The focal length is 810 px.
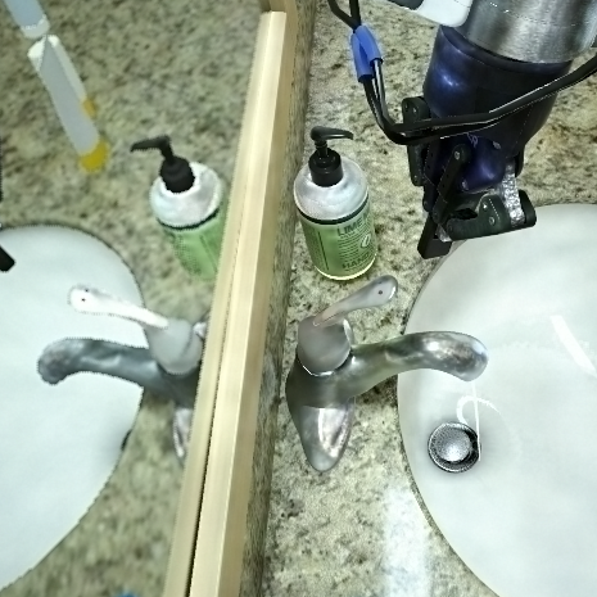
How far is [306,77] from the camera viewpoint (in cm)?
94.1

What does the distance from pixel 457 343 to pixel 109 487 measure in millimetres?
339

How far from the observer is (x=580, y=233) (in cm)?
85.7

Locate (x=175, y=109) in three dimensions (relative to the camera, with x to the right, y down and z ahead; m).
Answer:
(-0.080, -0.122, 0.519)

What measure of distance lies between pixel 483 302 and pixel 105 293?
57.6 centimetres

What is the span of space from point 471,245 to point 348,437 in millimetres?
274

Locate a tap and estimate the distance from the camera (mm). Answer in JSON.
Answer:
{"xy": [329, 394], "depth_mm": 702}

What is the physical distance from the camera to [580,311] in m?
0.878

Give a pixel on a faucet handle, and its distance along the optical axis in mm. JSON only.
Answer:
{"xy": [315, 331], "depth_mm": 656}

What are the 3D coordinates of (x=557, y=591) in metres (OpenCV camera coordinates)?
(0.237, 0.267, 0.743)

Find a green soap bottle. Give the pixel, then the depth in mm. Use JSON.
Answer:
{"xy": [333, 250], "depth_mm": 753}

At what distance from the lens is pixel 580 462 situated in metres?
0.819

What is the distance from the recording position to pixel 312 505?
0.691 meters

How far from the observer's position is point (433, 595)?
2.093ft

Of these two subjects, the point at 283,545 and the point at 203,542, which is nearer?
the point at 203,542

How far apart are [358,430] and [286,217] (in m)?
0.225

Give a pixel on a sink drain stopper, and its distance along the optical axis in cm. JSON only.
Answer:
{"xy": [452, 448], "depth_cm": 84.9}

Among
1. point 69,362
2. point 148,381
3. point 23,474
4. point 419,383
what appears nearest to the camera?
point 23,474

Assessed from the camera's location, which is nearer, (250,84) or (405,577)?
(405,577)

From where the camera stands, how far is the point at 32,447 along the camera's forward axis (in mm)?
338

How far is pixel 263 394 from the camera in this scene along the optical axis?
68.7 centimetres
